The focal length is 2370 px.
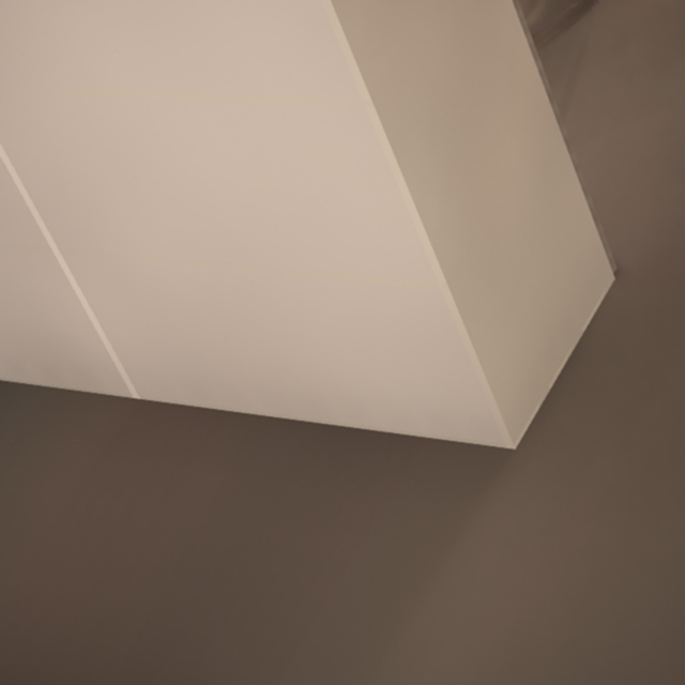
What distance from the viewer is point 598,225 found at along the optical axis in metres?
4.187

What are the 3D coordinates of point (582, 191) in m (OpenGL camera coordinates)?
(0.419, 0.264, -4.125)

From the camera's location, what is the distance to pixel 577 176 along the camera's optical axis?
13.461 ft

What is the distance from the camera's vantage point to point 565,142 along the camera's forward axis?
159.69 inches

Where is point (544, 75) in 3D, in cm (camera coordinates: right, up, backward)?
(33.8, 44.8, -397.1)

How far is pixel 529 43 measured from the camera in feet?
12.857

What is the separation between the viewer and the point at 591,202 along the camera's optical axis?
4155 mm

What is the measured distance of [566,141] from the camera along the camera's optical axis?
405.9 centimetres

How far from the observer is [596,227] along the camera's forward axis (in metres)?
4.181

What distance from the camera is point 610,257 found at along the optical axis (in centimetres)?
423.6

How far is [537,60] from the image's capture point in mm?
3948
